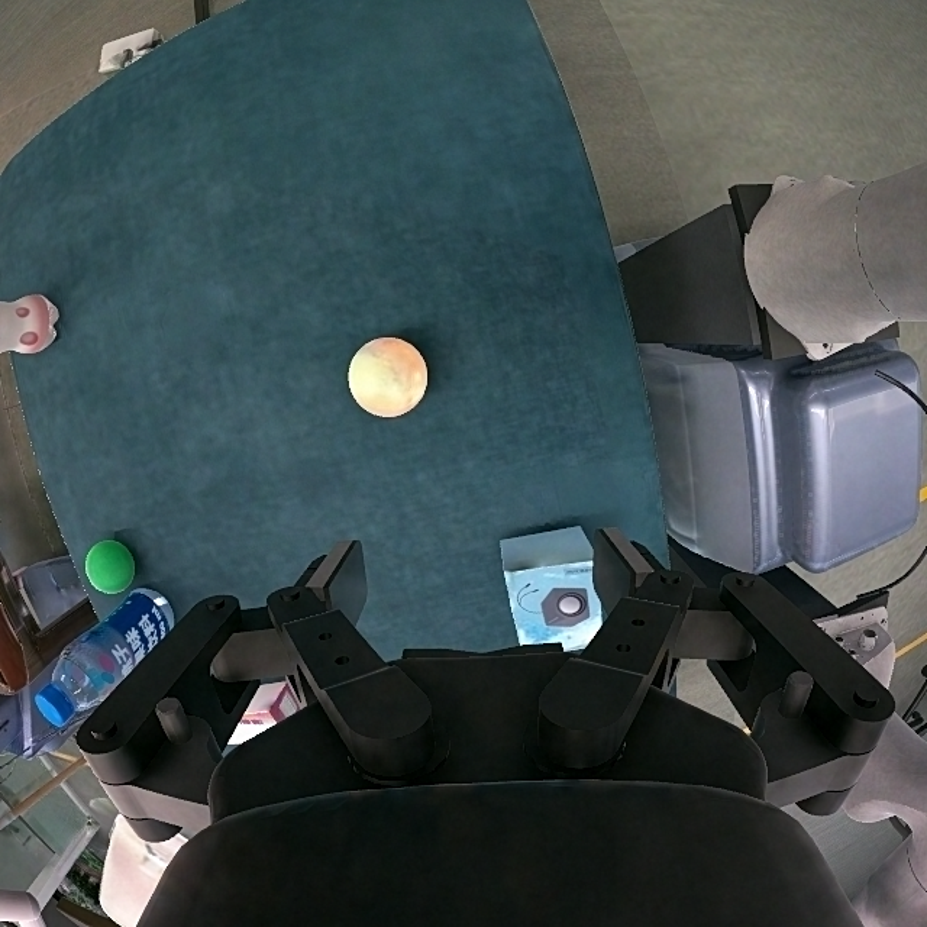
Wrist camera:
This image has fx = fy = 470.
To get the point at column 816, row 249 straight ahead of the gripper, up or down in its camera view?
1) up 2) down
Answer: 1) up
How do I reposition the tool tip sideways and up or down so it's aimed at the ball near column 388, row 391?
1) left 63 millimetres; down 43 millimetres 2) right 63 millimetres; up 43 millimetres 3) right 63 millimetres; down 43 millimetres 4) left 63 millimetres; up 43 millimetres
Answer: 4) left 63 millimetres; up 43 millimetres
Is my hand nearer to the point at column 344, row 484 or to the point at column 204, row 509?
1) the point at column 344, row 484 2) the point at column 204, row 509
Answer: 1) the point at column 344, row 484
Which way is the point at column 816, row 249, left or right of the gripper jaws?
1) left 2) right
Answer: 2) right
How far forward is the ball near column 388, row 391, measured from the fingertips along where the gripper points?
1) 60 millimetres 2) 208 millimetres 3) 112 millimetres
Answer: 2) 208 millimetres
How far forward is the point at column 816, row 249, measured from the fingertips along where the gripper points?
1) 73 millimetres 2) 159 millimetres 3) 749 millimetres 4) 345 millimetres
Answer: 2) 159 millimetres
